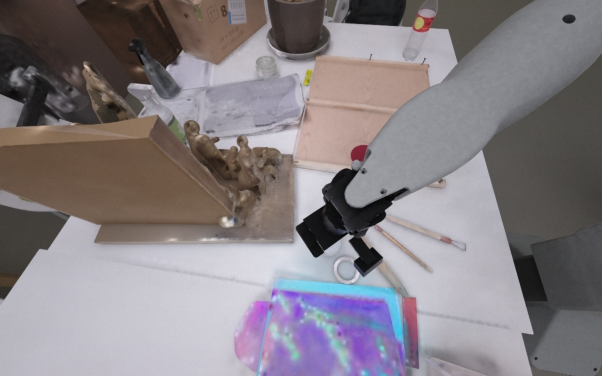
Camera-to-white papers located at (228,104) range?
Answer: 79 cm
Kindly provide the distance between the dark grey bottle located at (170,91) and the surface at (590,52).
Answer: 101 cm
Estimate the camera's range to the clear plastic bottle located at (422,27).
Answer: 79 cm
